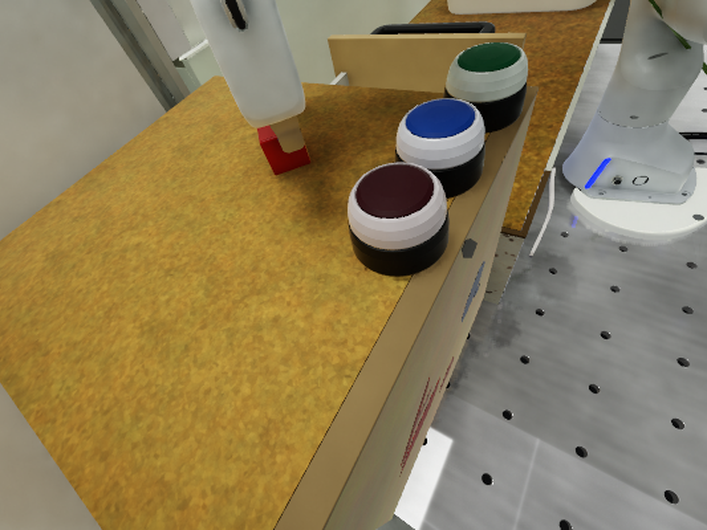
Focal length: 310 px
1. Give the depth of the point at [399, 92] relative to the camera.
33 cm.
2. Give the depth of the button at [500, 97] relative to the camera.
24 cm.
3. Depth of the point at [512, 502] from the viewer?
44 cm.
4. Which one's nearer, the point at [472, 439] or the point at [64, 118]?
The point at [64, 118].
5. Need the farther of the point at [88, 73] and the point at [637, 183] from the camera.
The point at [637, 183].
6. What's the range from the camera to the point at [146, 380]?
19 cm.
